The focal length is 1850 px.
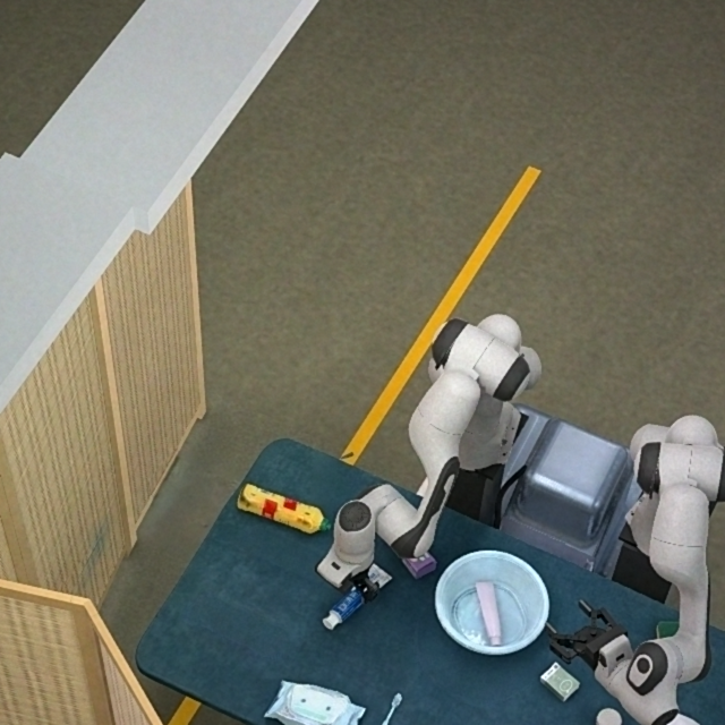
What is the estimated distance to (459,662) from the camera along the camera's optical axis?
4.189 metres

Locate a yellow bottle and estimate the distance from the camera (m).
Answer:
(262, 503), 4.339 m

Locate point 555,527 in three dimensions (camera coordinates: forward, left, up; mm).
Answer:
(4556, -476, -406)

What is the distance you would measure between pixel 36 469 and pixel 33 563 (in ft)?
0.956

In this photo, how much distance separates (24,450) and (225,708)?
0.728 meters

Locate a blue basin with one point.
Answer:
(519,587)

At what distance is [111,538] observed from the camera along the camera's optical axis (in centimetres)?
496.9

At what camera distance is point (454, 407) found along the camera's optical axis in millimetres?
3819

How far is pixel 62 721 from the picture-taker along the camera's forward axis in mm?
3708

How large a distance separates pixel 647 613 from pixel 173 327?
1.474m

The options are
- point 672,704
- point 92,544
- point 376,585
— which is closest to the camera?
point 672,704

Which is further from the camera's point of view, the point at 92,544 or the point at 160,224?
the point at 92,544

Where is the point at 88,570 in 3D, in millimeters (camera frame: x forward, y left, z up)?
(4835, 716, -544)

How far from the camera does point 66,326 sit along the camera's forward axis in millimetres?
4071

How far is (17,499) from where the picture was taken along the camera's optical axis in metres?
4.051

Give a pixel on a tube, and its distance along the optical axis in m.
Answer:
(489, 605), 4.246 m

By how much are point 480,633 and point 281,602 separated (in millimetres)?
463

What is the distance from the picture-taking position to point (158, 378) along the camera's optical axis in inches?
193.25

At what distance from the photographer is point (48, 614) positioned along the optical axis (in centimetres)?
331.3

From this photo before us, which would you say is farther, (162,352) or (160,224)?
(162,352)
